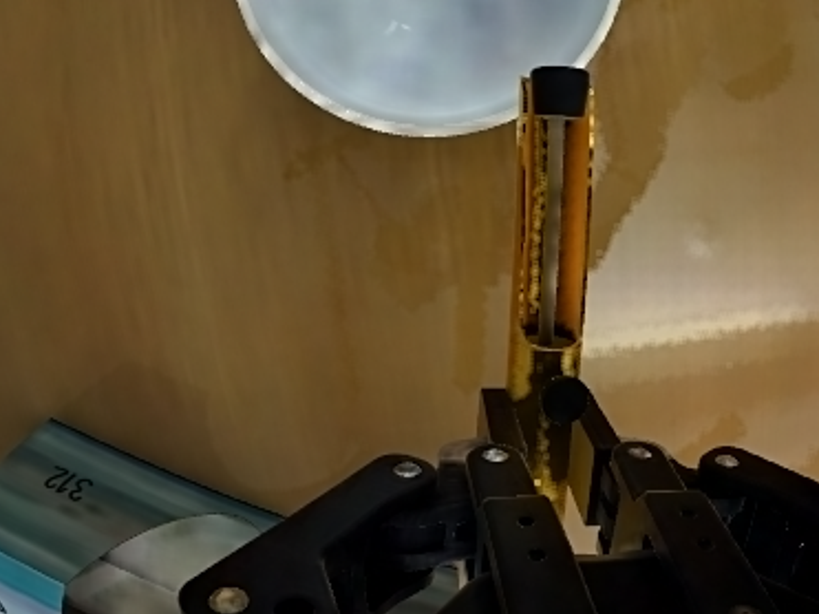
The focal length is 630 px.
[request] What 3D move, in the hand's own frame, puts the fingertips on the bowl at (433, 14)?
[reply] 2.6 centimeters to the left, 12.7 centimeters up, 9.7 centimeters forward
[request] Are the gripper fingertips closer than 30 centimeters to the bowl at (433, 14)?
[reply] yes
